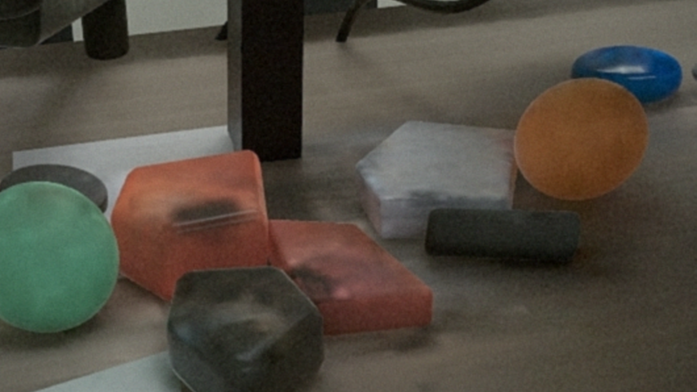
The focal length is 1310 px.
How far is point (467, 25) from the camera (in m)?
1.031
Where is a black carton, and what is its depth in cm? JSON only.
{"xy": [266, 19], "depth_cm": 76.8}
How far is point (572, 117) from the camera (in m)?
0.682
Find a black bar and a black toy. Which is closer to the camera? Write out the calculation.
Black bar: at (534, 238), depth ≈ 65.3 cm
Black toy: at (228, 329), depth ≈ 55.0 cm
Depths: 55.0 < 65.3
Closer to the camera: black toy
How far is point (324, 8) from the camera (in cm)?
213.3
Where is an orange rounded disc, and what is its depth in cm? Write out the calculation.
Location: (567, 119)
Edges: (514, 138), (648, 138)
Size in the image = 648 − 514 = 134 px
Real size ≈ 7.0 cm
Depth = focal length × real size / size in the image = 1310 × 7.0 / 134 = 68.4 cm
